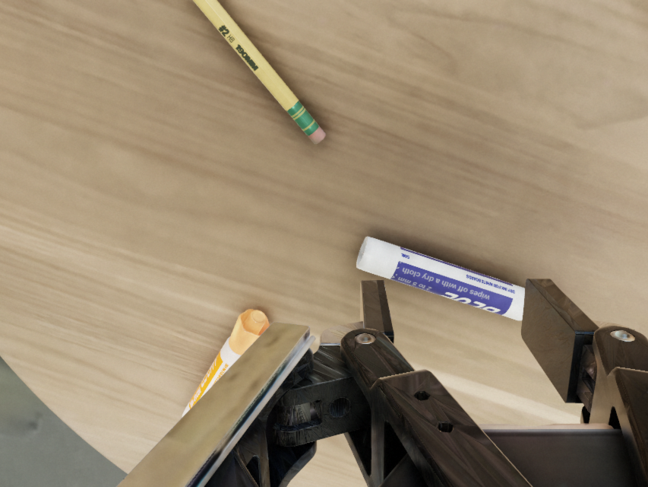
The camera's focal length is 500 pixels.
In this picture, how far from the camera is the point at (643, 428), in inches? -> about 3.1 in
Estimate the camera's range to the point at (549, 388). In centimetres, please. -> about 30.7 cm
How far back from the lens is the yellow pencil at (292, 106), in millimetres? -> about 213 mm
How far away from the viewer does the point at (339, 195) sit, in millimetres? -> about 244 mm
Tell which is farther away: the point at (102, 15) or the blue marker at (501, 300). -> the blue marker at (501, 300)
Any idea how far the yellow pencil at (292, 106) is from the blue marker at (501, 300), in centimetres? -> about 14.0 cm
